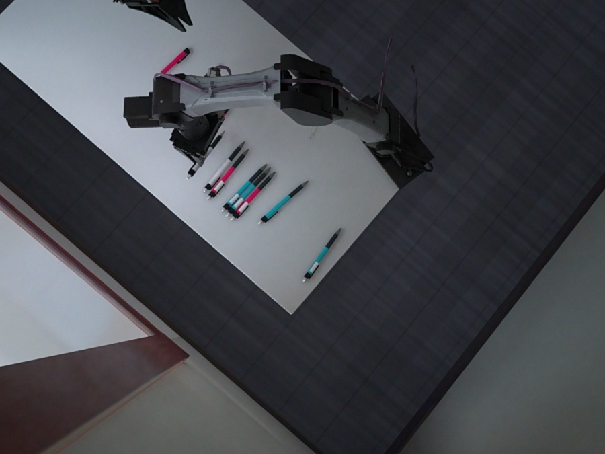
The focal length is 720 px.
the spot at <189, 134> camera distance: 4.5 feet
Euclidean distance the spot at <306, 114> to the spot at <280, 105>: 0.2 feet
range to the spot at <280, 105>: 3.8 feet
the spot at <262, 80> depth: 3.8 feet
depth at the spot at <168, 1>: 4.4 feet
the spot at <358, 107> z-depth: 4.3 feet
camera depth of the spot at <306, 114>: 3.9 feet
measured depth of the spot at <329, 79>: 4.0 feet
